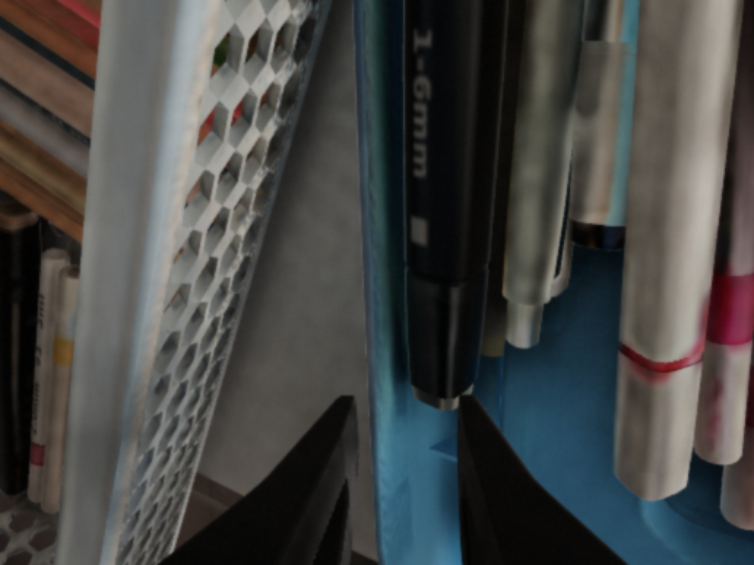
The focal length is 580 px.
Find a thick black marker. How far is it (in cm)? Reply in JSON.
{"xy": [447, 310], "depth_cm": 12.3}
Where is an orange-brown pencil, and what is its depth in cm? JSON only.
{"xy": [28, 22], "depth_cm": 15.9}
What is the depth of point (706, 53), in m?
0.083
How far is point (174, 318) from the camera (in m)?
0.126
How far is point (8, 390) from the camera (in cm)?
23.0
